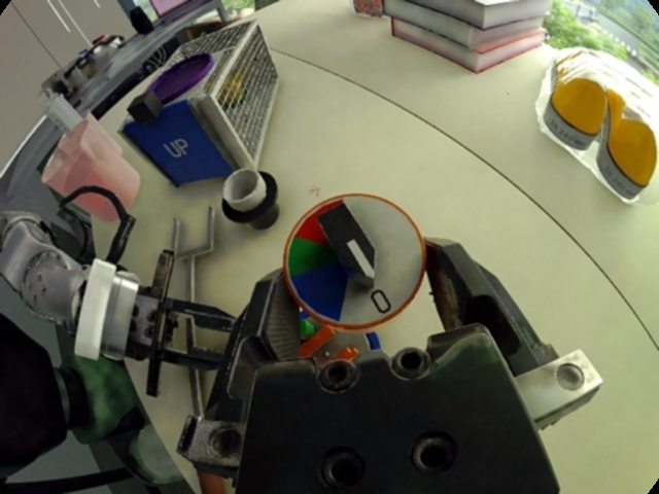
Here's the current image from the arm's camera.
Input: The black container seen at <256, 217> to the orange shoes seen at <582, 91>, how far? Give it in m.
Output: Just about 0.334 metres.
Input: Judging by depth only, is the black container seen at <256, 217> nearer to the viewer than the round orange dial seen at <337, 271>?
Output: nope
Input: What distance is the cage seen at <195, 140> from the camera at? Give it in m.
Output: 0.213 metres or so.
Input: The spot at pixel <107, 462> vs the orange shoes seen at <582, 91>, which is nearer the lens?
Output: The orange shoes seen at <582, 91> is closer to the camera.
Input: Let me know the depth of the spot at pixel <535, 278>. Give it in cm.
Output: Its depth is about 17.9 centimetres.
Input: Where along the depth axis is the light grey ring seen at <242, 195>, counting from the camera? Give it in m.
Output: About 0.226 metres.
